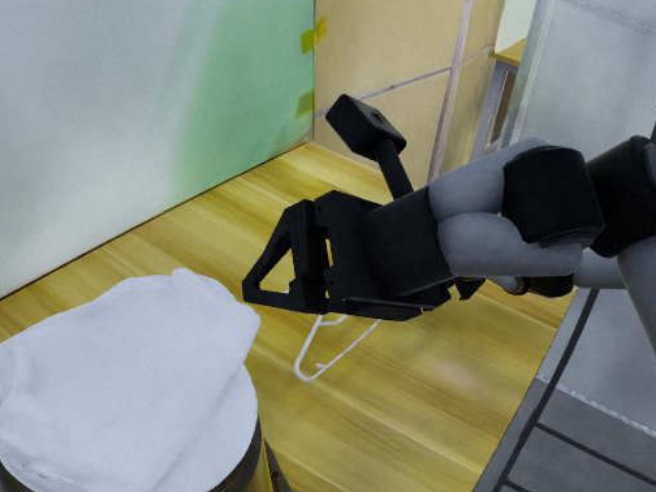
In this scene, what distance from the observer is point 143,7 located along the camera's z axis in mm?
1013

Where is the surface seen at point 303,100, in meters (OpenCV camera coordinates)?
(-0.058, -0.346, 1.522)

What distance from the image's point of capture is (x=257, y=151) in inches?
56.01

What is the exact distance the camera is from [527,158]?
0.348 meters

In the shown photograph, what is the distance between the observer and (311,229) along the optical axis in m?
0.384

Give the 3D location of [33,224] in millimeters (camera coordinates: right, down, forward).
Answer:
(-466, -25, 954)

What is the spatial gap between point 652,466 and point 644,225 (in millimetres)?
1779

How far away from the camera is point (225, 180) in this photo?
135.8 centimetres

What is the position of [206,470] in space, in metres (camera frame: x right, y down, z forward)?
(-0.112, 0.210, 0.573)

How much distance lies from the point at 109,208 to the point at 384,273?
2.733 ft

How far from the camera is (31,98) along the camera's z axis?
0.879 m

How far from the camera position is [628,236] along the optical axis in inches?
14.24

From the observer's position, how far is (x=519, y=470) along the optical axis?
5.659ft

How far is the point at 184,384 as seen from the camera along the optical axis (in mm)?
581
